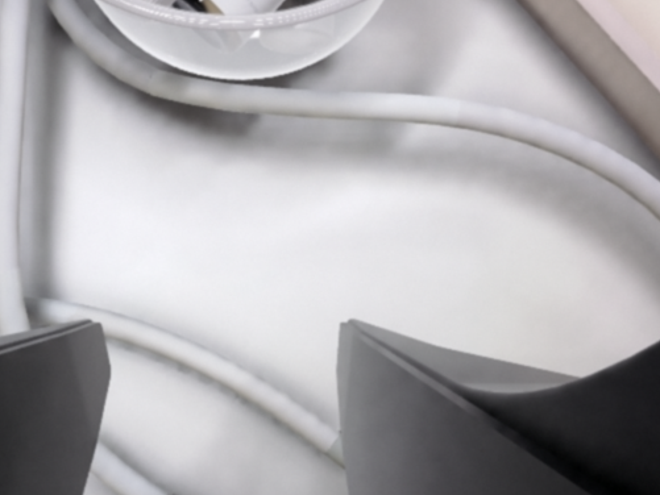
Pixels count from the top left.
[request] How much distance separates the camera from the clear round tub located at (327, 29) (mm)?
[reply] 191 millimetres
[request] What's the z-distance of pixel (610, 228) from the camera (mm)?
[reply] 236 millimetres
[request] What's the distance from my viewpoint to the white cable located at (272, 400) (mm)?
[reply] 212 millimetres
[request] So how far away from us is pixel (71, 121) in this picture (mm)?
[reply] 222 millimetres
[request] How far away does pixel (37, 166) sit from the point where this was shot (mm)?
[reply] 220 millimetres
